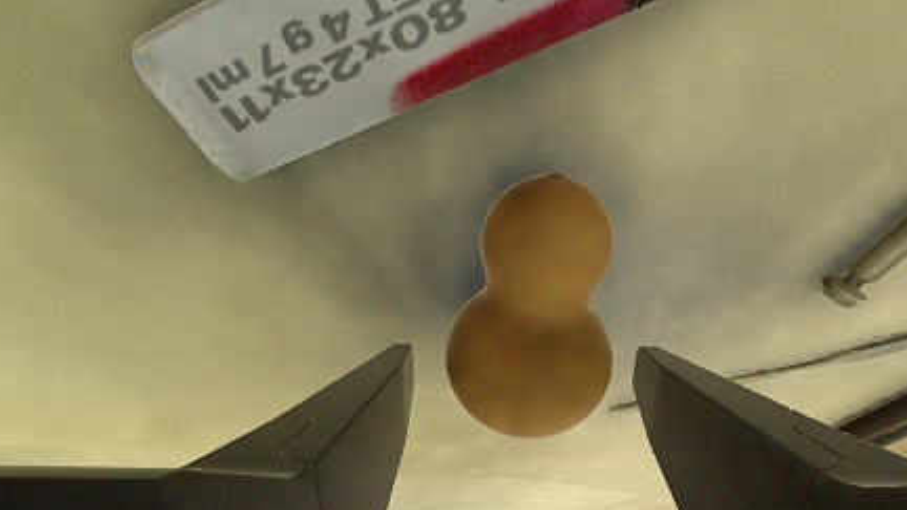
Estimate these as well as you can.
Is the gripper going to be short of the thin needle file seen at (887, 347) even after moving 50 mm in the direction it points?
no
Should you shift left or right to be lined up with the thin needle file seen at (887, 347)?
right
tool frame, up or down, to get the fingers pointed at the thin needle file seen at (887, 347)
down
